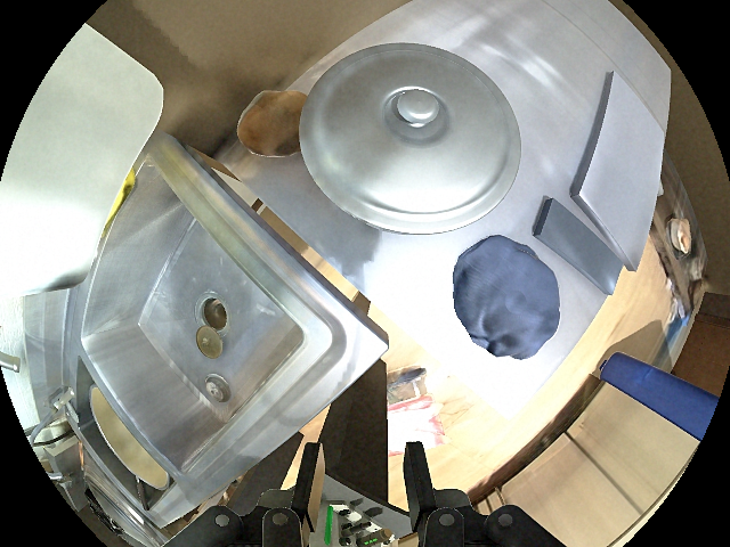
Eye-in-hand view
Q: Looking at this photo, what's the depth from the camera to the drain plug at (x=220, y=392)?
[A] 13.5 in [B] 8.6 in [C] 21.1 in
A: C
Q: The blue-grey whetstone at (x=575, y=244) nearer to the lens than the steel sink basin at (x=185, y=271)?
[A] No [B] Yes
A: B
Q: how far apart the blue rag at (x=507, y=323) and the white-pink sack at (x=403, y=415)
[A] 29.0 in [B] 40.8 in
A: A
